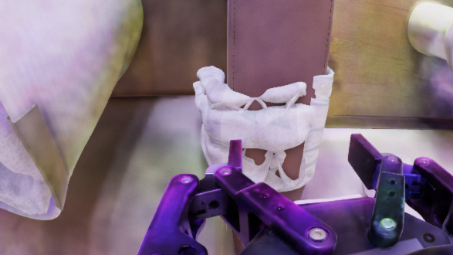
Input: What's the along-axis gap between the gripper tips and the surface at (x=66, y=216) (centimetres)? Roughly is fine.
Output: The surface at (x=66, y=216) is 8 cm ahead.
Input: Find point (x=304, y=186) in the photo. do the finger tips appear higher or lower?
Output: In the photo, the finger tips appear higher than point (x=304, y=186).
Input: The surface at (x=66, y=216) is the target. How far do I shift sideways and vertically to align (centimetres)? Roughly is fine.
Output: About 30 cm left and 16 cm down.
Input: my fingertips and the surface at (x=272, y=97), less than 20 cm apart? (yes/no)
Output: Yes.
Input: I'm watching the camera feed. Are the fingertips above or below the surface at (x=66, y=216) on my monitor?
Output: In the photo, the fingertips are above the surface at (x=66, y=216).
